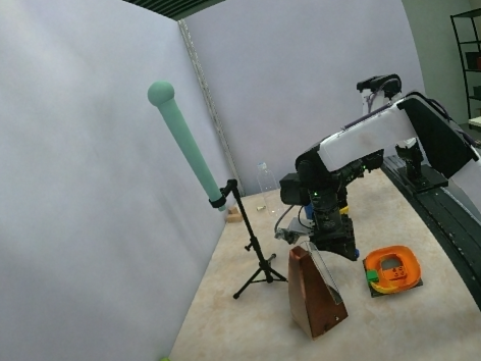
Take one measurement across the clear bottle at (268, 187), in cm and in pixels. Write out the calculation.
Real size: about 19.6 cm
Opposite edges: (262, 168), (278, 216)
Size in the image = sqrt((278 - 262)^2 + (216 - 168)^2) = 51 px
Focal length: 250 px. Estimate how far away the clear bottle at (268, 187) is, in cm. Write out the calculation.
Depth = focal length * real size / size in the image = 250 * 19.6 / 51 = 96.1 cm
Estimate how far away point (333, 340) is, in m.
0.426
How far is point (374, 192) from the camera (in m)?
0.867
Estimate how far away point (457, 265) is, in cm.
44.4
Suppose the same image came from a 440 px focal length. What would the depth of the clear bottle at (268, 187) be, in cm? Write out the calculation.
Depth = focal length * real size / size in the image = 440 * 19.6 / 51 = 169.1 cm
